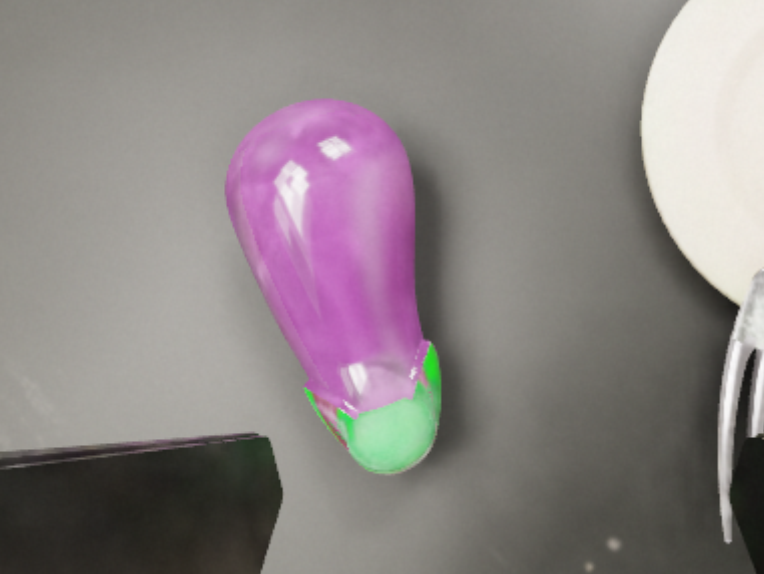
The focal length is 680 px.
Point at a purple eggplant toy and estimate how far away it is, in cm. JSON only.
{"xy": [307, 251], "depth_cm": 13.0}
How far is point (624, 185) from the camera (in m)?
0.162
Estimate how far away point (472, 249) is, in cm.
16.2
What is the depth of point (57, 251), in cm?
16.8
